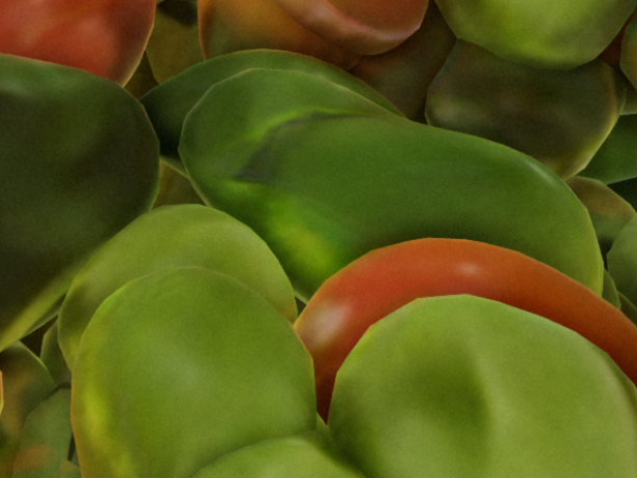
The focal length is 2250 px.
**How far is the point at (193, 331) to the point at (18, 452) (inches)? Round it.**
3 inches

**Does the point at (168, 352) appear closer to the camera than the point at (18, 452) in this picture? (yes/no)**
Yes

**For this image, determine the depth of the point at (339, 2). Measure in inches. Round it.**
14 inches

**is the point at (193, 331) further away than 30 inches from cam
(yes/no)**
No

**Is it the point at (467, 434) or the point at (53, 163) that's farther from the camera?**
The point at (53, 163)

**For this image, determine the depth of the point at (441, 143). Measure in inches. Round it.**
13 inches

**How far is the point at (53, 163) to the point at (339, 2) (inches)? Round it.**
2 inches

